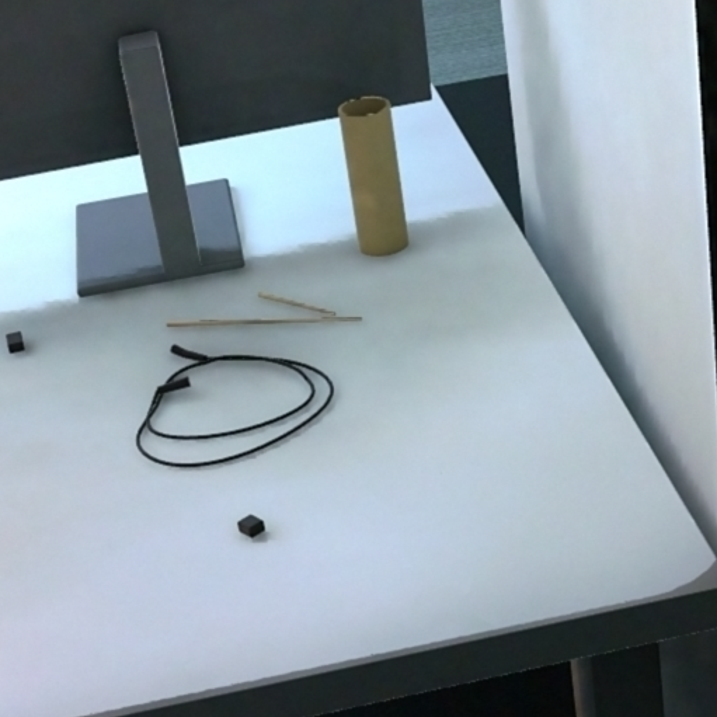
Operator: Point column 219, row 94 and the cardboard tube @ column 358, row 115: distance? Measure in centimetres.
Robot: About 14 cm apart.
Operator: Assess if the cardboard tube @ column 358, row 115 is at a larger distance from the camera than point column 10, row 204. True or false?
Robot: false
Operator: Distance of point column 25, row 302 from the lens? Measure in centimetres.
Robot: 174 cm or so.
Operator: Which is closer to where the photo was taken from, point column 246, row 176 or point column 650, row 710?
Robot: It's point column 650, row 710.
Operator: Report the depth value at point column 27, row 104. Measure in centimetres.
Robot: Roughly 168 cm.
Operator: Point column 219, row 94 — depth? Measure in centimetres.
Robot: Close to 172 cm.
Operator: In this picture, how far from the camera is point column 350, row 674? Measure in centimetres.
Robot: It's roughly 121 cm from the lens.
